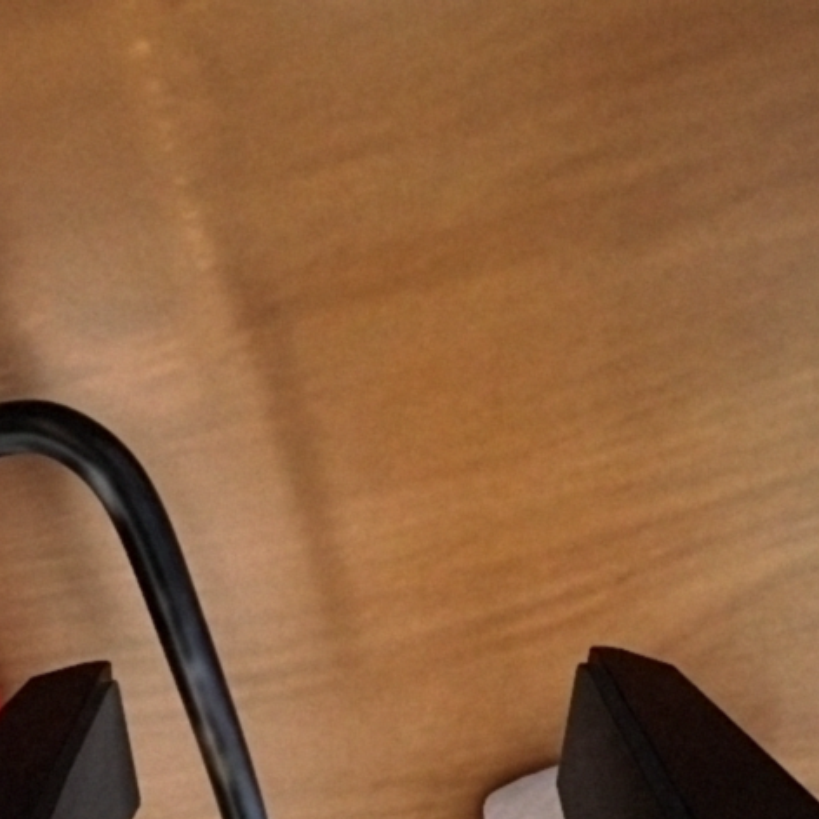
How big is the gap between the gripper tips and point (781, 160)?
4.5 inches
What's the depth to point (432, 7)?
4.5 inches
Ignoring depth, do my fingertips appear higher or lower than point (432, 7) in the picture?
Lower
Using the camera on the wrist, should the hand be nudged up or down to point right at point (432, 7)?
Up
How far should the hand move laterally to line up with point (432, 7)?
Right 0.5 inches
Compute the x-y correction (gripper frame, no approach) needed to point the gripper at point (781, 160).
Right 2.9 inches; up 2.5 inches
